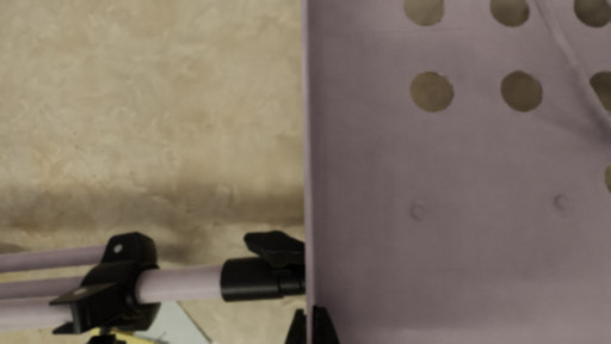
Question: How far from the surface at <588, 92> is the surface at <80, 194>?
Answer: 0.346 m

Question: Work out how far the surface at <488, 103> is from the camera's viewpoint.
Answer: 0.118 m

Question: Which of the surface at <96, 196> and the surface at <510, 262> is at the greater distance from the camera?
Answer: the surface at <96, 196>

